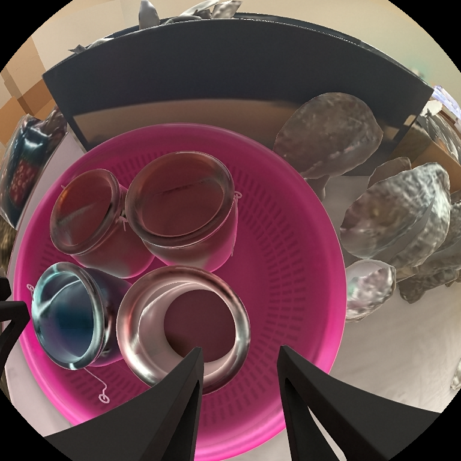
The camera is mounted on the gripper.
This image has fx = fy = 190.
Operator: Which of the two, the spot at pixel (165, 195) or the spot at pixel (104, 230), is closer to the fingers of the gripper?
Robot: Closer one's the spot at pixel (104, 230).
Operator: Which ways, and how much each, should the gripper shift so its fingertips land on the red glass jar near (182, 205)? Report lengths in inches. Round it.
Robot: Roughly 2 inches left, 2 inches up and 6 inches forward.
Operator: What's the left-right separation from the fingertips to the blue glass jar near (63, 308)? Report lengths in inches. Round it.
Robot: Roughly 6 inches left for the blue glass jar near (63, 308).
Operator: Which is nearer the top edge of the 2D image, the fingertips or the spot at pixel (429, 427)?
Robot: The fingertips are closer to the top edge than the spot at pixel (429, 427).
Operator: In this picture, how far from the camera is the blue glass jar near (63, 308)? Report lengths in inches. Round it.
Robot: It's about 5 inches away.
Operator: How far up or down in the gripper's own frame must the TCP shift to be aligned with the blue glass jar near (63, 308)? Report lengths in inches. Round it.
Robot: The TCP, moving up or down in the gripper frame to center on the blue glass jar near (63, 308), needs to go 1 inch down.
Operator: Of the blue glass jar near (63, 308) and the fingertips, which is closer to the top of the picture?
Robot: The blue glass jar near (63, 308) is closer to the top edge than the fingertips.
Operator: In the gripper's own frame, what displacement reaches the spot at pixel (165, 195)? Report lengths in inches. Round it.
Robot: In the end effector's own frame, reaching the spot at pixel (165, 195) takes a move of 3 inches left, 3 inches up and 5 inches forward.
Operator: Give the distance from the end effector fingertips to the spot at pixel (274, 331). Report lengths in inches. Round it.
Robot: Approximately 3 inches.
